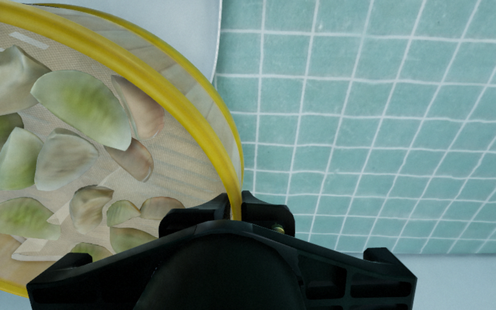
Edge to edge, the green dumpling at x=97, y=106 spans 3.5 cm.
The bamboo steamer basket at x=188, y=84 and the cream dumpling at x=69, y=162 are 10.9 cm apart.
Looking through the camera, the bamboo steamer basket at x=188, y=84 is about 13.9 cm away.
